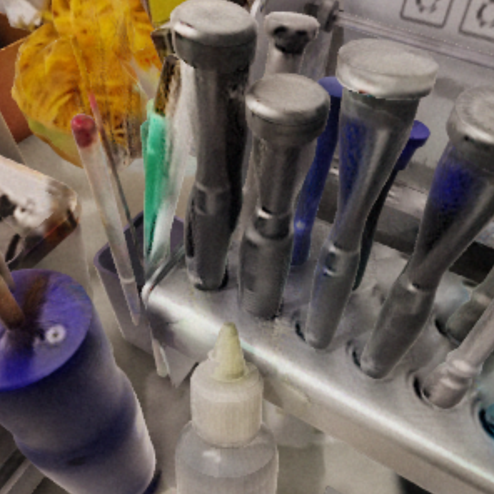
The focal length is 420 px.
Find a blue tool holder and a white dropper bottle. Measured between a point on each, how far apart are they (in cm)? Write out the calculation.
Blue tool holder: at (79, 413), depth ≈ 11.3 cm
White dropper bottle: at (242, 471), depth ≈ 13.0 cm
Gap across the image ≈ 4.9 cm
Depth gap = 13.0 - 11.3 = 1.7 cm
Distance = √(gap across the image² + depth gap²) = √(4.9² + 1.7²) = 5.2 cm
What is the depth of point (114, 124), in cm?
21.6
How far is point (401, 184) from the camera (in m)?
0.149
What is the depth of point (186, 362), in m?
0.215
